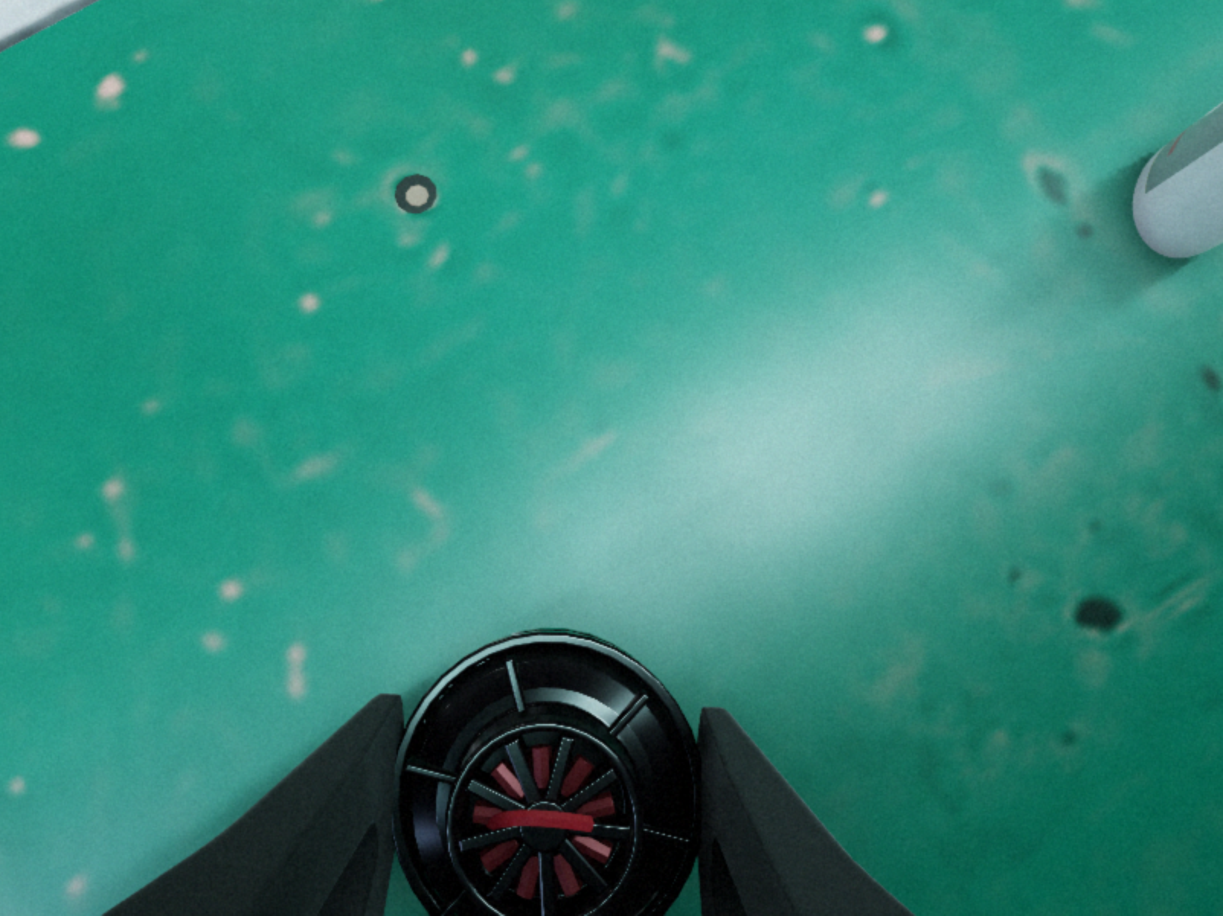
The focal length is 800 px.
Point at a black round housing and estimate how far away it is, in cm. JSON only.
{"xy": [557, 799], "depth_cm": 8.7}
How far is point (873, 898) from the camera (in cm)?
6.2
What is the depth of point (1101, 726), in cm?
14.0
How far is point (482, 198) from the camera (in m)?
0.159
